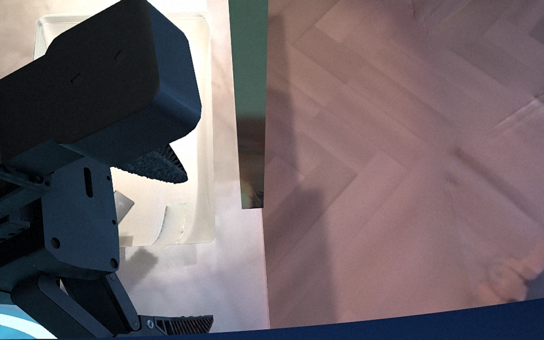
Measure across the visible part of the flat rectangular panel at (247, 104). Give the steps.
Real size ≈ 3.4 cm
Edges: (234, 104), (266, 104)
Apparent size = 266 - 234 = 32 px
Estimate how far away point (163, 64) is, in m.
0.216
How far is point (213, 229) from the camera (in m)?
1.260
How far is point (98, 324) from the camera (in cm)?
30.3
